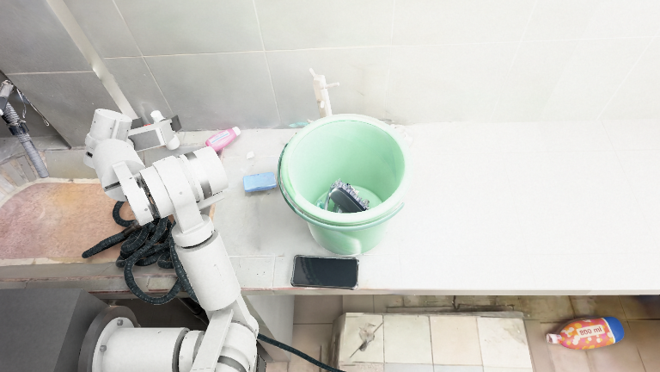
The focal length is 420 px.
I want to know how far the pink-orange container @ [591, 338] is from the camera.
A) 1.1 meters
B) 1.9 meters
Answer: B
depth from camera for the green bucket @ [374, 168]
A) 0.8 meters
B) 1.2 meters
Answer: B
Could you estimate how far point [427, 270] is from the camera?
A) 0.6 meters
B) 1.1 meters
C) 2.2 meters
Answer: B
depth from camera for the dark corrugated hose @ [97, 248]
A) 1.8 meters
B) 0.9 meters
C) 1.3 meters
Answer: C
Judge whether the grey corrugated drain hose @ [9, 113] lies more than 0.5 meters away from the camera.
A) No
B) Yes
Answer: B
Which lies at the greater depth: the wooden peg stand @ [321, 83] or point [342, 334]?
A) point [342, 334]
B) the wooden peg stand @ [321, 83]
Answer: A
